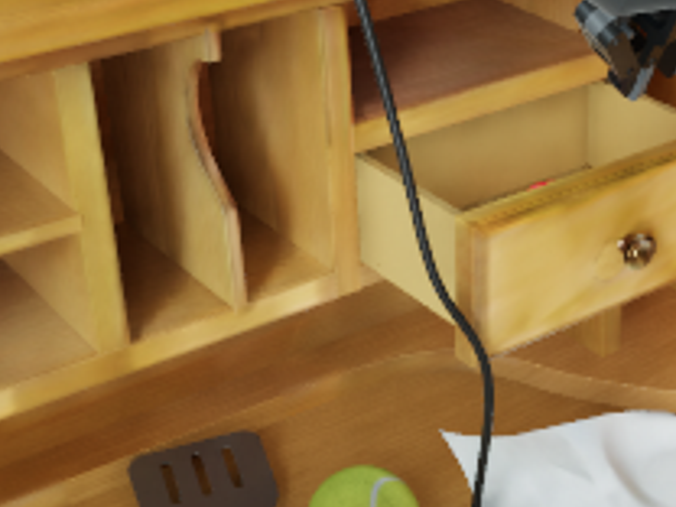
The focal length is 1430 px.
depth from camera for the surface at <99, 89>
Tell me briefly. Answer: The surface at <99, 89> is at a depth of 86.0 centimetres.
depth of the surface at <498, 219>
Answer in a sentence. Answer: Looking through the camera, the surface at <498, 219> is about 71.7 centimetres away.
Which is farther out, the surface at <66, 167> or the surface at <456, 401>? Answer in a sentence. Answer: As for the surface at <66, 167> and the surface at <456, 401>, the farther away is the surface at <456, 401>.
Which of the surface at <593, 385> or the surface at <651, 193> is the shorter distance from the camera? Answer in a sentence. Answer: Of the surface at <593, 385> and the surface at <651, 193>, the one in front from the camera's view is the surface at <651, 193>.
In the actual world, the surface at <66, 167> is how far from the surface at <456, 401>? Answer in a sentence. Answer: Going straight from the surface at <66, 167> to the surface at <456, 401> covers 37.3 centimetres.
Depth estimate for the surface at <394, 297>, please. Answer in a sentence. Answer: In camera coordinates, the surface at <394, 297> has a depth of 104.9 centimetres.
